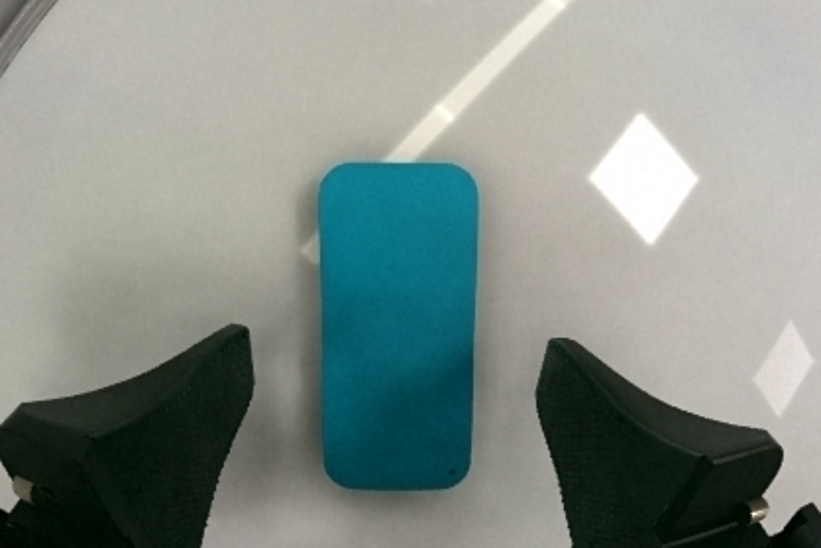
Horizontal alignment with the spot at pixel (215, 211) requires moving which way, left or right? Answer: left
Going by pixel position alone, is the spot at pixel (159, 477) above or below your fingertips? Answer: below
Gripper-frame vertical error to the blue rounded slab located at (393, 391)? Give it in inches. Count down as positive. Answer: 0.7
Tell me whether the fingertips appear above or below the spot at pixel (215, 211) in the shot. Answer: below
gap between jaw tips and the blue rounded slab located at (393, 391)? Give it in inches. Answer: 0.8
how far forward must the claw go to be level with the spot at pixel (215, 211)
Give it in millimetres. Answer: 42
